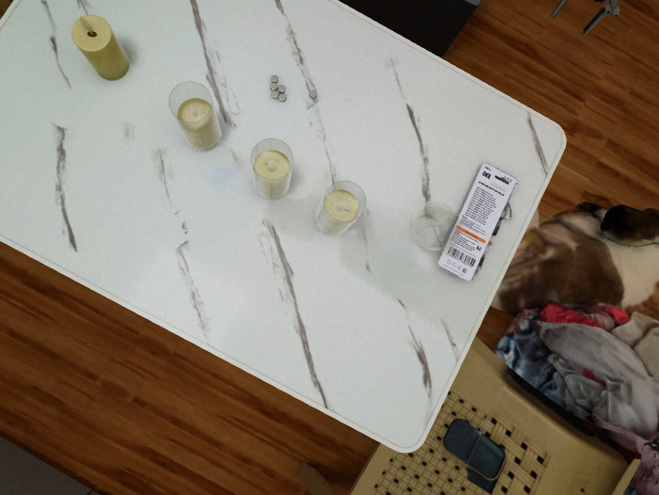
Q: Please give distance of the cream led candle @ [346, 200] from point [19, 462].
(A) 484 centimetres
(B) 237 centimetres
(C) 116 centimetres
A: C
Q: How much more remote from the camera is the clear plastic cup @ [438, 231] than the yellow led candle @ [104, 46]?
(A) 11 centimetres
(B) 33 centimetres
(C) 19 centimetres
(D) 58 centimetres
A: A
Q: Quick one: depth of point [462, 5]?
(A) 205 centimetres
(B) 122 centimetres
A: B
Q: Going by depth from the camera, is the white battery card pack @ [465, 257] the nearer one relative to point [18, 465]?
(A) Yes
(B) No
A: A
